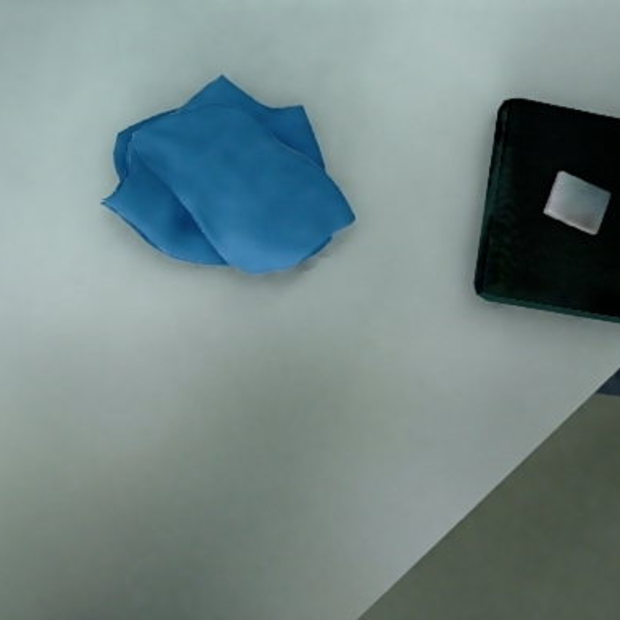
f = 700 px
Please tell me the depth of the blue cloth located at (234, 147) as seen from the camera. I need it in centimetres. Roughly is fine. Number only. 33
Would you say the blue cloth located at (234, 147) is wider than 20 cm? no
